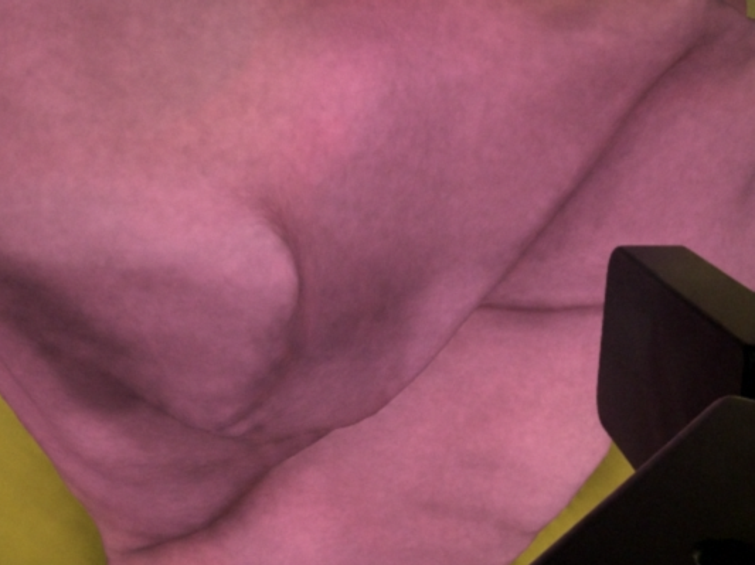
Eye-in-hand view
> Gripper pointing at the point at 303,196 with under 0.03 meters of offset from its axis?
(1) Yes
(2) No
1
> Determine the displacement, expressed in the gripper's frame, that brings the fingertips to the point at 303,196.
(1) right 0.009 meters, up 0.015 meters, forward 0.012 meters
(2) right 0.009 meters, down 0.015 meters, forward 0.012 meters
1
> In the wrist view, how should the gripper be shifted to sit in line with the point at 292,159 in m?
right 0.007 meters, up 0.019 meters
